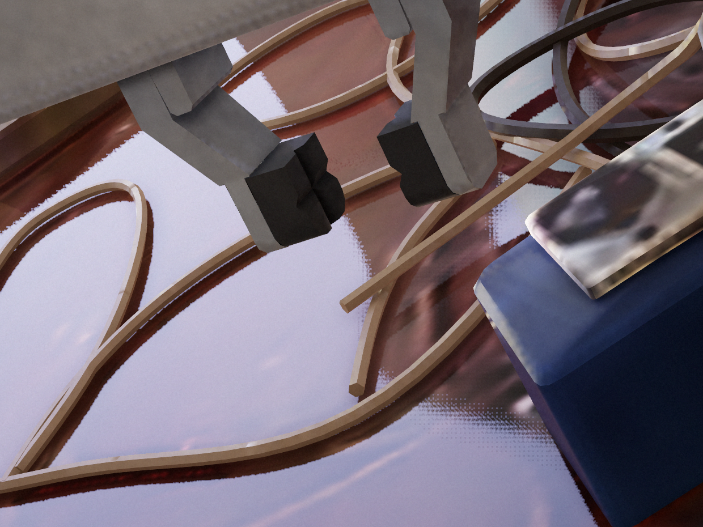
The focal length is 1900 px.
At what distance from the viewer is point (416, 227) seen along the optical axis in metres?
0.699

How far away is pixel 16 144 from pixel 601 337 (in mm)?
611

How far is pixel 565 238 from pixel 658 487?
0.071 m

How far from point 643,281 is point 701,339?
0.020 metres

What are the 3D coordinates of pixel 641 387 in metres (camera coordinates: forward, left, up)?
(0.476, -0.073, -0.031)

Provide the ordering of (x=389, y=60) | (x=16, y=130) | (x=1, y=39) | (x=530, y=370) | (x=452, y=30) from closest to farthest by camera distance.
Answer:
(x=452, y=30), (x=1, y=39), (x=530, y=370), (x=389, y=60), (x=16, y=130)

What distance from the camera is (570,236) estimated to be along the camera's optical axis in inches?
20.05

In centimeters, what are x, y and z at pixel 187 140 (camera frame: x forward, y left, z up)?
(38.2, 3.3, 2.5)

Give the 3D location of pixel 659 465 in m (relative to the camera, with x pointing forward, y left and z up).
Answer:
(0.484, -0.078, -0.052)

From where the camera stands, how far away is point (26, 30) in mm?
373

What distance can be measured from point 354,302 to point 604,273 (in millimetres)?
188

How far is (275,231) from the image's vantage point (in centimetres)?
38.6

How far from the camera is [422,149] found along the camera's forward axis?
0.366 meters

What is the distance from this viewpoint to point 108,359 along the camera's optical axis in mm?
743

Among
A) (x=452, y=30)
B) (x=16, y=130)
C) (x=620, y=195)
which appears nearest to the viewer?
(x=452, y=30)

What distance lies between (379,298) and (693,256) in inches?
7.85

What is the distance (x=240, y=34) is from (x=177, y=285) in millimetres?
410

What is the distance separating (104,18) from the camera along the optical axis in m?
0.365

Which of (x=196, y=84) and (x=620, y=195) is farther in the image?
(x=620, y=195)

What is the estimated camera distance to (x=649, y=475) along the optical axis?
1.588 ft

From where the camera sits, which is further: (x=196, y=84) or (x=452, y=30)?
(x=196, y=84)

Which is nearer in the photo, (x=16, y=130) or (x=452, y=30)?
(x=452, y=30)

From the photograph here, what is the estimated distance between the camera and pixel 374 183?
2.514 feet
